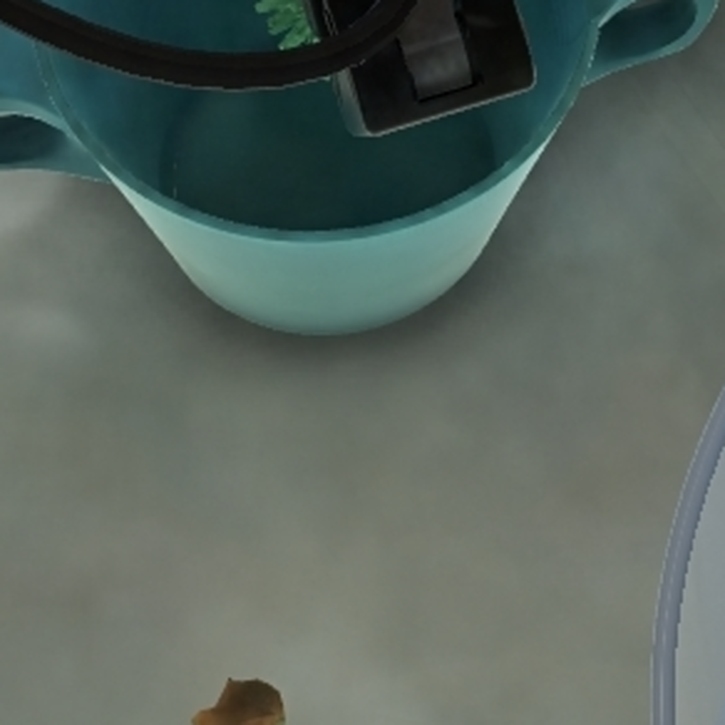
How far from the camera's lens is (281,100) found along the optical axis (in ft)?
2.883

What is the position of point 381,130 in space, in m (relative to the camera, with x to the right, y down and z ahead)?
(0.003, -0.035, 0.713)

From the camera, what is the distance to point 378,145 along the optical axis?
874mm

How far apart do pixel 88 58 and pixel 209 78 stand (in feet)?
0.053

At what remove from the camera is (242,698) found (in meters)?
0.814

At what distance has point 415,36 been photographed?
2.333ft

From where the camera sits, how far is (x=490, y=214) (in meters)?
0.822

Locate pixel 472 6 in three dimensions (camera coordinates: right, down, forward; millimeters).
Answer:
(17, -53, 712)

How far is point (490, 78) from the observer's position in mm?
711

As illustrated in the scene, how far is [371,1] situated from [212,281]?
138 mm

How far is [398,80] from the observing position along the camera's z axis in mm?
710

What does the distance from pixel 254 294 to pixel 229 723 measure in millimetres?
78

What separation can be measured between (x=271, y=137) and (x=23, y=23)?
0.259 m

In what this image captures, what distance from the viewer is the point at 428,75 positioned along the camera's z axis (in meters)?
0.711

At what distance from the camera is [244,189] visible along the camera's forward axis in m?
0.870

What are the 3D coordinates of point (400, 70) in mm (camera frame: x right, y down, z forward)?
(6, -43, 710)
